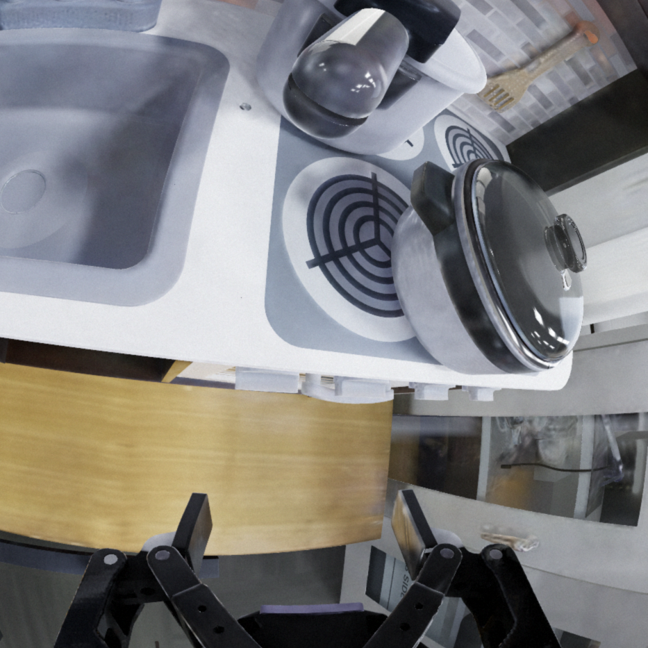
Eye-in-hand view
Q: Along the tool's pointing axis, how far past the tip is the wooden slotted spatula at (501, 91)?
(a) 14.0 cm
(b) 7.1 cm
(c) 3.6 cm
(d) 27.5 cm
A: (a) 14.0 cm
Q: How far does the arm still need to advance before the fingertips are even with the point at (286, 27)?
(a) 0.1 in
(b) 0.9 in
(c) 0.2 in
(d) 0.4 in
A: (b) 0.9 in
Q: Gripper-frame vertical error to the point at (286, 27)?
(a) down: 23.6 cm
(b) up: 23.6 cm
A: (b) up: 23.6 cm
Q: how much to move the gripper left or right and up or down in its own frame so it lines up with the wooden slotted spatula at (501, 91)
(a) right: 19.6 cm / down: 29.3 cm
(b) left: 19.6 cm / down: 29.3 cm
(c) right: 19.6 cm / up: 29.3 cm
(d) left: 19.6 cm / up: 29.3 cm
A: (c) right: 19.6 cm / up: 29.3 cm
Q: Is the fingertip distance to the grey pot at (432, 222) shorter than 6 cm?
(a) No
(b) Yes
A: (a) No
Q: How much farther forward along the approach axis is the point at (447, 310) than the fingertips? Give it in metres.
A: 0.015 m
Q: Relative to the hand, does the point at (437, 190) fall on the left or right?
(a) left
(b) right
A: (b) right
